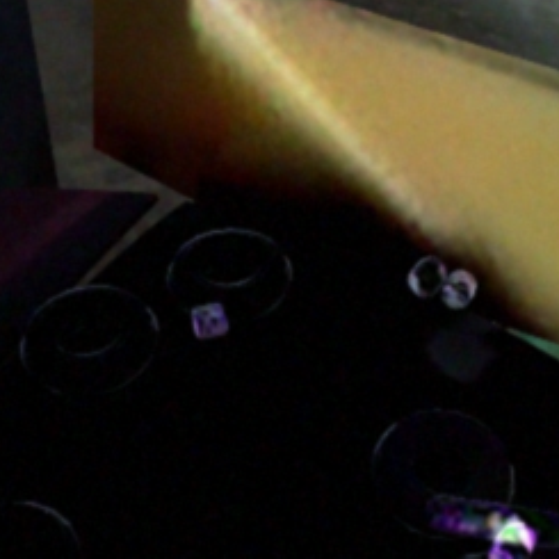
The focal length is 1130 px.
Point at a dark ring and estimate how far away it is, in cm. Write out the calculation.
Pixel: (188, 274)
Opposite edges: (173, 260), (286, 289)
Span in pixels = sqrt((286 - 173)^2 + (289 - 260)^2) = 117 px
Physical span: about 5.0 cm
Depth = focal length * physical span / span in pixels = 1130 * 5.0 / 117 = 48.3 cm
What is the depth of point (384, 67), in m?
0.538
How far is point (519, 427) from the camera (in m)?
0.443
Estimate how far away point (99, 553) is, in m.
0.388
